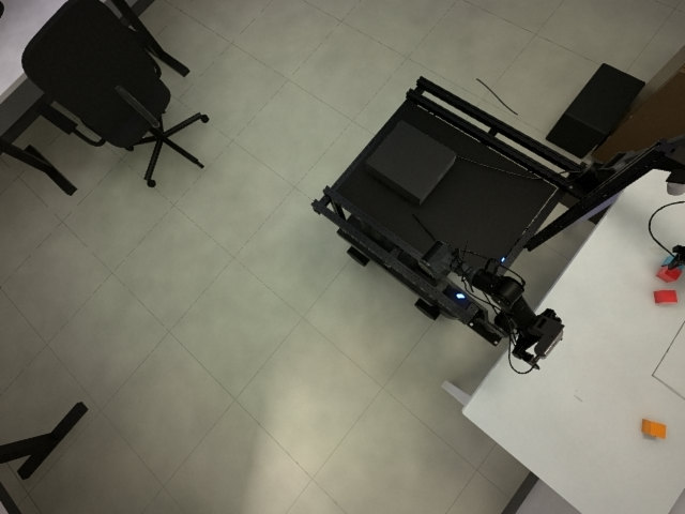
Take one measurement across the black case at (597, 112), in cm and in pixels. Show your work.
True size: about 24.5 cm
Opposite edges: (576, 96), (614, 125)
Apparent size = sqrt((614 - 576)^2 + (125 - 96)^2) = 48 px
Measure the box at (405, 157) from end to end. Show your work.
True size: about 26.8 cm
Opposite edges: (382, 142), (438, 180)
Apparent size = sqrt((438 - 382)^2 + (180 - 142)^2) = 68 px
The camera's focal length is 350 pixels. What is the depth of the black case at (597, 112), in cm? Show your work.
Depth = focal length * true size / apparent size = 350 * 24.5 / 48 = 178.6 cm
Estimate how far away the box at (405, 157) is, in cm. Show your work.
Depth = focal length * true size / apparent size = 350 * 26.8 / 68 = 137.9 cm
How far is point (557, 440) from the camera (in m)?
1.090
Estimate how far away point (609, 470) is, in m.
1.053
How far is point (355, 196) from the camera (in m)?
1.386
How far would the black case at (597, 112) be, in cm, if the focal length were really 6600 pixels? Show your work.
Depth = focal length * true size / apparent size = 6600 * 24.5 / 48 = 3368.8 cm
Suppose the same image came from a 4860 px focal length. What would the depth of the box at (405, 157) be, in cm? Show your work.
Depth = focal length * true size / apparent size = 4860 * 26.8 / 68 = 1915.4 cm
